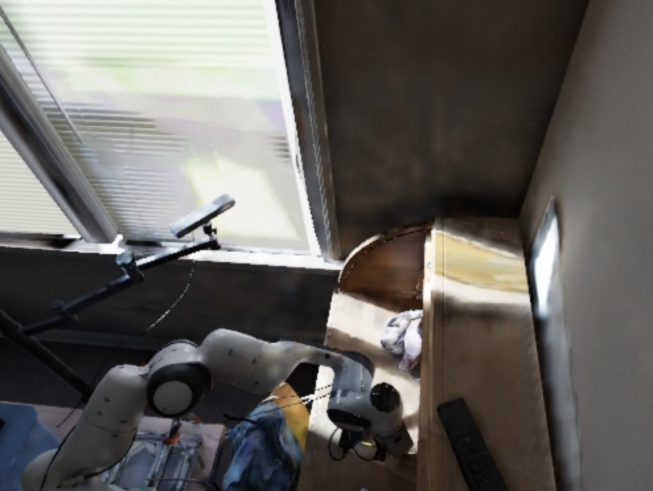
the spot at (42, 376) camera distance: 245.4 cm.
spatial distance the spot at (4, 467) to the spot at (52, 442): 17.4 cm.
real distance the spot at (446, 404) to the spot at (169, 375): 54.9 cm.
the spot at (42, 376) / the spot at (163, 392) distance: 198.5 cm.
estimated depth of the spot at (169, 375): 88.8 cm.
less depth (the spot at (163, 392) vs the spot at (368, 445)): The spot at (163, 392).
